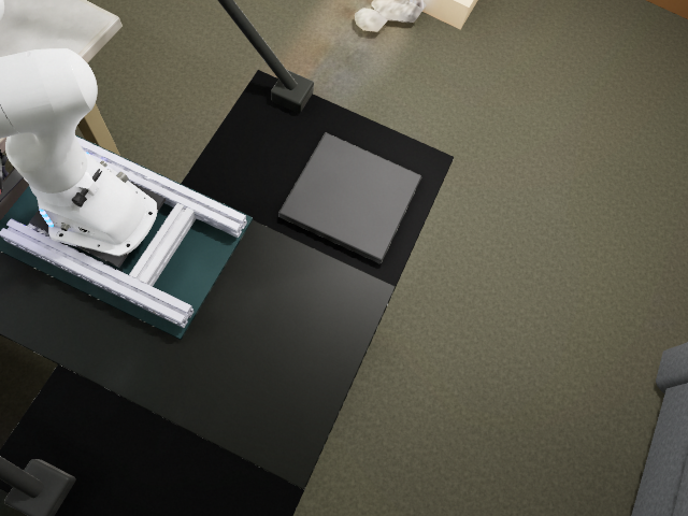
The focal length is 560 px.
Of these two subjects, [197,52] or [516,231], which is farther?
[197,52]

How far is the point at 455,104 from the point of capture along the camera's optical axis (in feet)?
7.660

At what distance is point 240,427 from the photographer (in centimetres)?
107.4

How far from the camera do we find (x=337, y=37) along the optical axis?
2.406 m

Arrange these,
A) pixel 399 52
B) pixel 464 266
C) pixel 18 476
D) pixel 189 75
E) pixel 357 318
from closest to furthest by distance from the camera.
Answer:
pixel 18 476
pixel 357 318
pixel 464 266
pixel 189 75
pixel 399 52

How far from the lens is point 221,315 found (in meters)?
1.152

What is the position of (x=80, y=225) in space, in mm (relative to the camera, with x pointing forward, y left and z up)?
(1069, 500, 62)

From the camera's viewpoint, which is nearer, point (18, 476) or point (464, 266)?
point (18, 476)

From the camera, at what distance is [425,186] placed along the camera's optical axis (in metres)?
1.319

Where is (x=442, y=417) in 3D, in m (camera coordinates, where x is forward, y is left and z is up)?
(1.849, -0.322, -0.523)

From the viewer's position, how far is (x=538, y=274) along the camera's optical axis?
208.0cm

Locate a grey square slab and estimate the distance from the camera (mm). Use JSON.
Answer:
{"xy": [346, 182], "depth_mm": 1276}

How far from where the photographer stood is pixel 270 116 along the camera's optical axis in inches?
53.08

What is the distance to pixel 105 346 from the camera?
1104 millimetres

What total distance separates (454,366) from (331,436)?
0.477 m

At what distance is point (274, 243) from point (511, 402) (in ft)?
3.617

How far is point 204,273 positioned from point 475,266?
3.880ft

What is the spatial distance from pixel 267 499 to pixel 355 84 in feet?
5.710
